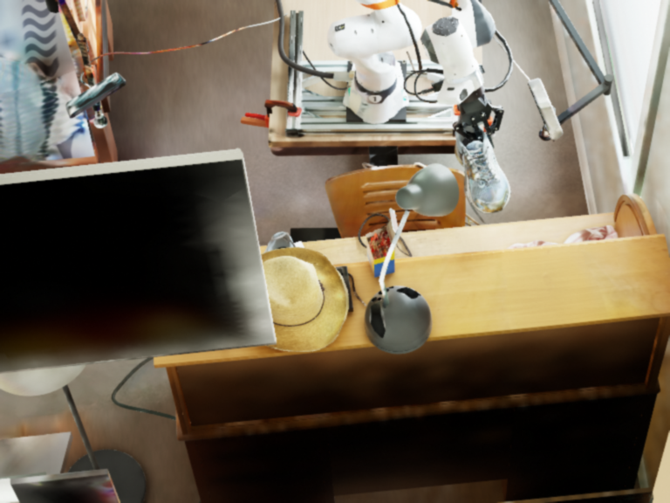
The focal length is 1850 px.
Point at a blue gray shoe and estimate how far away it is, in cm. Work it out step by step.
Location: (477, 168)
Edge pixels: (464, 180), (498, 164)
Span in pixels = √((498 - 464)² + (180 - 164)²) = 38 px
True span ≈ 9.5 cm
Depth = focal length · true span / span in pixels = 1850 · 9.5 / 38 = 462.5 cm
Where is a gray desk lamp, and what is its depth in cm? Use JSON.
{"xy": [429, 193], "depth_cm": 420.7}
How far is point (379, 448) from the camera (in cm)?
501.7
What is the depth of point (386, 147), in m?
5.279
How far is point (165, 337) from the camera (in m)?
4.255
